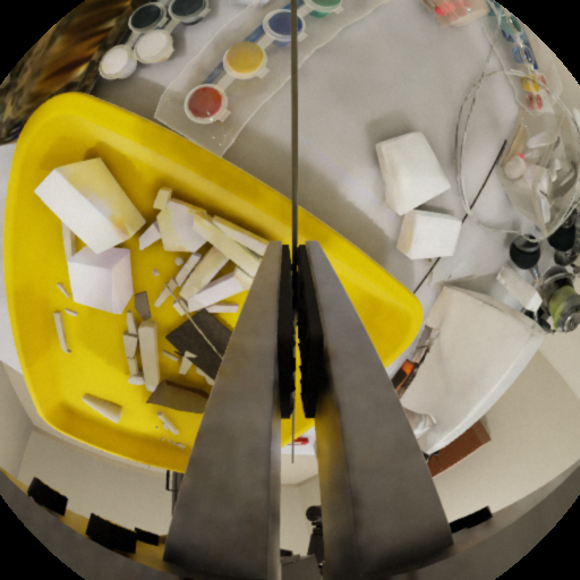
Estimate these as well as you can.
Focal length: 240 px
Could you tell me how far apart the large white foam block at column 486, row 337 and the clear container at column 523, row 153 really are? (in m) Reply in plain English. I'd say 0.166 m.
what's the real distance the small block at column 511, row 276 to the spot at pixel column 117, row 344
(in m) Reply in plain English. Best guess: 0.382 m.
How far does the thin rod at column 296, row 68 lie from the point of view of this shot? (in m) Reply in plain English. Close to 0.041 m.
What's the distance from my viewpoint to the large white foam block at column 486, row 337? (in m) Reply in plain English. 0.176 m from the camera.
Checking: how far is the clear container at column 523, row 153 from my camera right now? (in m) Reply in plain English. It's roughly 0.105 m from the lens.
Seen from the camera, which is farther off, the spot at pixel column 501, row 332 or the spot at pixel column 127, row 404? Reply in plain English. That's the spot at pixel column 127, row 404.
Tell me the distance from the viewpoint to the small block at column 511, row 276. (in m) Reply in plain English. 0.185 m or so.
